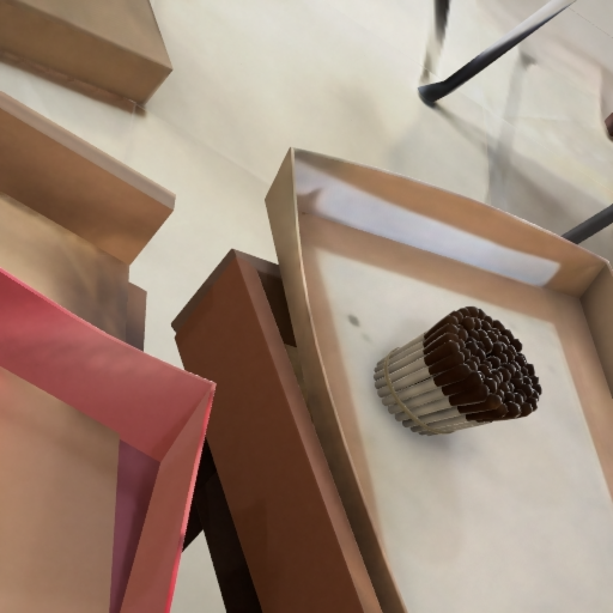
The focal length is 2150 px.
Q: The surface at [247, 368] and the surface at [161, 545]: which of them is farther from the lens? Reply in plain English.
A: The surface at [247, 368] is farther.
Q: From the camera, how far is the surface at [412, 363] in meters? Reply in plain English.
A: Around 1.103 m.
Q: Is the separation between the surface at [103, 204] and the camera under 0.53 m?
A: Nope.
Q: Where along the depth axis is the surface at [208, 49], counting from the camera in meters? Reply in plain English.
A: Somewhere near 3.062 m.
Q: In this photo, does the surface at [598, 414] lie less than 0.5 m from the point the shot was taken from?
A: Nope.
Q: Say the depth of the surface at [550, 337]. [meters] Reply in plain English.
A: About 1.251 m from the camera.
